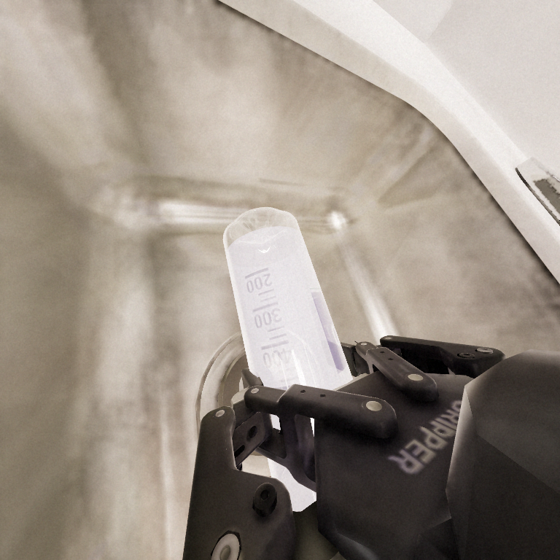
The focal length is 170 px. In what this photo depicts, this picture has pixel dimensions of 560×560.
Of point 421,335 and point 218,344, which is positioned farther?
point 421,335

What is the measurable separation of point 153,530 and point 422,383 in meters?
0.176

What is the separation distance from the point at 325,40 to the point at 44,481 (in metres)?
0.254

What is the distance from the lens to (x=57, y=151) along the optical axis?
3.87 inches

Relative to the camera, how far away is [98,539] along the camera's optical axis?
8.8 centimetres

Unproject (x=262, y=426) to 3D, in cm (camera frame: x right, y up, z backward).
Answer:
(-0.8, -7.1, -8.3)

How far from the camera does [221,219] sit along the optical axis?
19.3 cm

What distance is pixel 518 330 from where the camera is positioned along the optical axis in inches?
5.12

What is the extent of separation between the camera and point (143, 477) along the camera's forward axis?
10.8cm

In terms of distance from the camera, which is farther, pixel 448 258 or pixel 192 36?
pixel 448 258

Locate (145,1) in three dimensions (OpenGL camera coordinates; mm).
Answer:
(-60, 124, -76)

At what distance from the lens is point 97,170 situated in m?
0.122

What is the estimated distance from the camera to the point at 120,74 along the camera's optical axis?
0.304 feet

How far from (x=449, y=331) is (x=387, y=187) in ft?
0.546

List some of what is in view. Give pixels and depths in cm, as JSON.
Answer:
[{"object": "water bottle", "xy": [281, 333], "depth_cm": 10.6}]

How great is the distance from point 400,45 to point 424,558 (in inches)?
12.87

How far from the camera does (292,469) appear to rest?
2.79 inches

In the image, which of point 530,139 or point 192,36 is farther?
point 530,139
